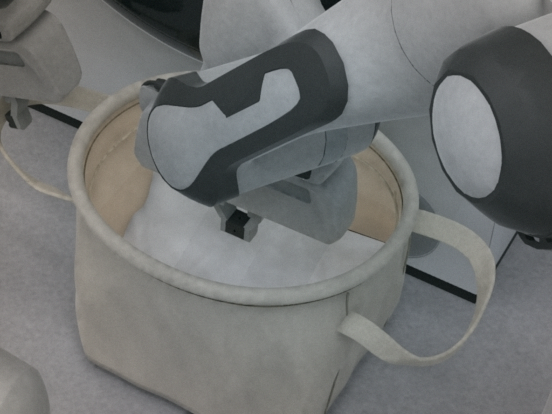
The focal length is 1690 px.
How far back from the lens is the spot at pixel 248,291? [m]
1.37 m
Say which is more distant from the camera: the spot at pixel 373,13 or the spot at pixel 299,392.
the spot at pixel 299,392
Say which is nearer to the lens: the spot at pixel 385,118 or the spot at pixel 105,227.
the spot at pixel 385,118
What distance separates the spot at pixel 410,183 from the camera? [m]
1.46 m
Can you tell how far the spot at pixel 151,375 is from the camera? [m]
1.54 m
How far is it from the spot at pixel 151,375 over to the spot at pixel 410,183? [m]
0.30 m
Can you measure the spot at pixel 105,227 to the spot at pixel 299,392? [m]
0.22 m
